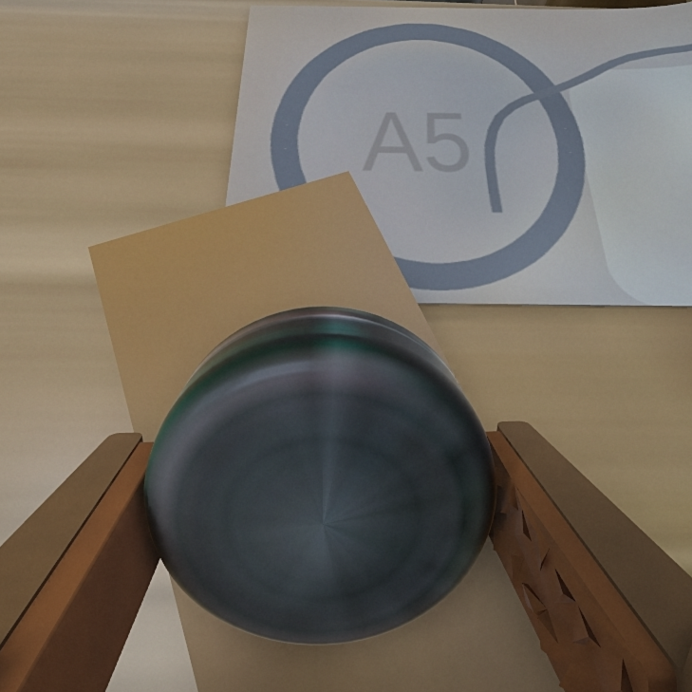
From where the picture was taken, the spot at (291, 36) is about 275 millimeters away.
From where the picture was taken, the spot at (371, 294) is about 123 millimeters away.
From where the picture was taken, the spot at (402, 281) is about 125 millimeters away.
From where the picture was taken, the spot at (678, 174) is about 245 millimeters away.
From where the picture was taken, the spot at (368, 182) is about 235 millimeters away.
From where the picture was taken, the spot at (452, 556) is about 56 millimeters away.
